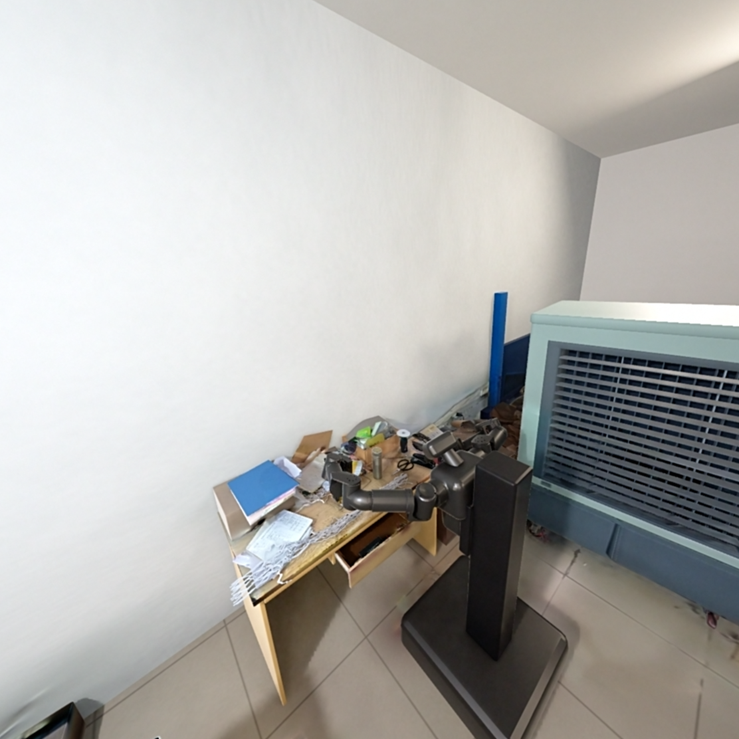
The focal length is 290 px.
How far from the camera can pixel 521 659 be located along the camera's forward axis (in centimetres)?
140.4

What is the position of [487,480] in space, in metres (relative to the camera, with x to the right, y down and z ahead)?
(0.447, 0.426, 1.161)

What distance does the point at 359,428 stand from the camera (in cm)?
211.5

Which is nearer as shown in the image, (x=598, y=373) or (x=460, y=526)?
(x=460, y=526)

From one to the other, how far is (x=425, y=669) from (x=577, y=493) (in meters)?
1.288

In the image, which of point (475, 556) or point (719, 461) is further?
point (719, 461)

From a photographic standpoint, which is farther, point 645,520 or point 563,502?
point 563,502

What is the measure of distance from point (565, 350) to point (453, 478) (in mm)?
1144

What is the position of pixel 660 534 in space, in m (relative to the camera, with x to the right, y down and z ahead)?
(1.569, 0.892, 1.672)

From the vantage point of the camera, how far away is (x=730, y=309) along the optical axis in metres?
1.590

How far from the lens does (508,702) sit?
1.277 meters

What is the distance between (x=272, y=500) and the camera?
4.757 ft

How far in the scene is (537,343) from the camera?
181.9 cm

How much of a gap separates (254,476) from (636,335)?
2.091m

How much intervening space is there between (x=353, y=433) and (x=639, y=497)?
5.433 ft

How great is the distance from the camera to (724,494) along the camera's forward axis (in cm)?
144.7

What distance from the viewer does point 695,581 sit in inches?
64.70
